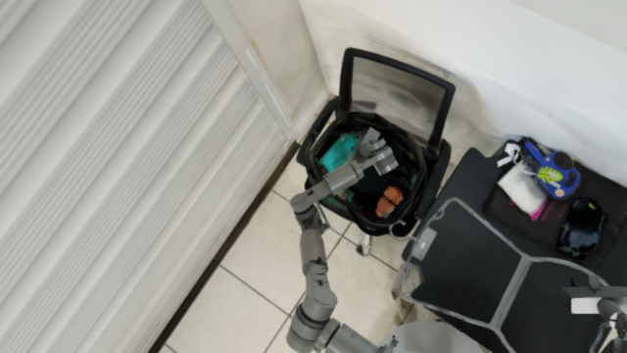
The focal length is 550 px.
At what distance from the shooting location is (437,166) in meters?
2.055

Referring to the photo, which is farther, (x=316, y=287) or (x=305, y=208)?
(x=305, y=208)

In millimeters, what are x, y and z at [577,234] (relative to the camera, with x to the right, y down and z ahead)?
(878, 194, 1836)

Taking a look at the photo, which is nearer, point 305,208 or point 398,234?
point 305,208

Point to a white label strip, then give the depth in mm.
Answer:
(510,148), 1958 mm

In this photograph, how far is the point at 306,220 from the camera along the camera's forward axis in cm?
173.6

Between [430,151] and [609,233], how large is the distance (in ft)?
2.225

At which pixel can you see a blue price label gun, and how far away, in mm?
[555, 183], 1876 mm

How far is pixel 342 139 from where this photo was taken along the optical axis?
2134 mm

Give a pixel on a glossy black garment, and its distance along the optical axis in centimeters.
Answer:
(586,238), 182.8 centimeters

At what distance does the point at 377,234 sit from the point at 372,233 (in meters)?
0.018

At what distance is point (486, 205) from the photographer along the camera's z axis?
6.352 feet

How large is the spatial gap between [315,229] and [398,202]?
1.723ft

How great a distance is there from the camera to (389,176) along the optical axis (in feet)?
7.018

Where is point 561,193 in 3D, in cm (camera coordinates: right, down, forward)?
(84.0, 5.8, 186.6)

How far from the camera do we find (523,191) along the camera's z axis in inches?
75.58

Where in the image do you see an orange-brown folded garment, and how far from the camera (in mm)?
(383, 201), 2089 mm

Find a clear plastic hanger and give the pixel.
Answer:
(426, 239)

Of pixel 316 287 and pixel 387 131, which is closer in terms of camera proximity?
pixel 316 287

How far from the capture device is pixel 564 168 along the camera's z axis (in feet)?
6.182

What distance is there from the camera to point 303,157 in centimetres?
217.0

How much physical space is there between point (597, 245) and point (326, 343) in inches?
39.81
